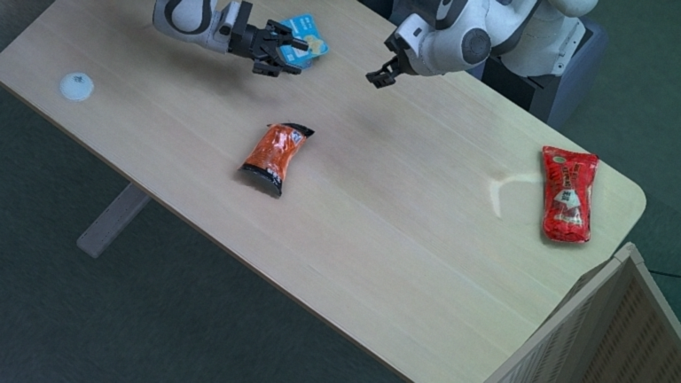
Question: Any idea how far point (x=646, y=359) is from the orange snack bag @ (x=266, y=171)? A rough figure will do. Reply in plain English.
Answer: It comes to 1.2 m.

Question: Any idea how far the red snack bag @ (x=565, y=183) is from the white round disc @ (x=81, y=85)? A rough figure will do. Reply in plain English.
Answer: It comes to 1.1 m.

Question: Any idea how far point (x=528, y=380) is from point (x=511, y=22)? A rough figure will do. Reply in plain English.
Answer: It comes to 0.8 m.

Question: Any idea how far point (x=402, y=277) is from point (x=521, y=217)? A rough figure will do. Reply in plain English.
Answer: It comes to 0.3 m.

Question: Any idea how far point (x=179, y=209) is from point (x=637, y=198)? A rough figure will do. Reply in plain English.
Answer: It comes to 1.0 m.

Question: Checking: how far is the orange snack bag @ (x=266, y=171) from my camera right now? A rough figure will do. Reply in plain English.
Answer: Approximately 3.4 m.

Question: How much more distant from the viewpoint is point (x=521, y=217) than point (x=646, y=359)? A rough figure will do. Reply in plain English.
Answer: Something like 1.0 m.

